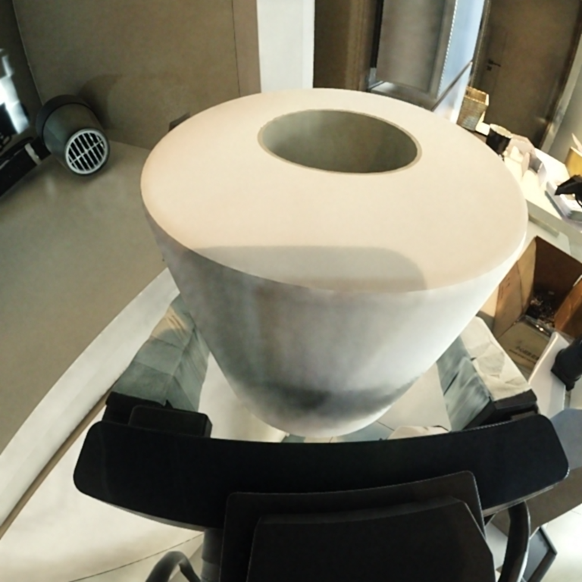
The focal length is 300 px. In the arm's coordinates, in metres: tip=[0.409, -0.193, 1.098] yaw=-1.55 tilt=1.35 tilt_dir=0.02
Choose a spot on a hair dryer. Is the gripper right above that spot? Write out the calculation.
Hair dryer: at (70, 136)
Going straight down, the gripper lands at: (296, 464)
Error right in the image ≈ -0.221 m
Error up in the image ≈ 0.154 m
Image right, in the arm's axes = (cos(yaw), sin(yaw)) = (cos(-1.55), sin(-1.55)) = (0.021, -1.000)
Image up, in the arm's axes = (-sin(yaw), cos(yaw)) = (1.000, 0.021)
Move = error right * image right + error up * image up = -0.221 * (0.021, -1.000) + 0.154 * (1.000, 0.021) = (0.149, 0.224) m
Target = tip + move = (0.409, -0.193) + (0.149, 0.224) = (0.558, 0.031) m
Distance to move = sqrt(0.149^2 + 0.224^2) = 0.269 m
Lined up (within 0.02 m)? 0.269 >= 0.02, so no
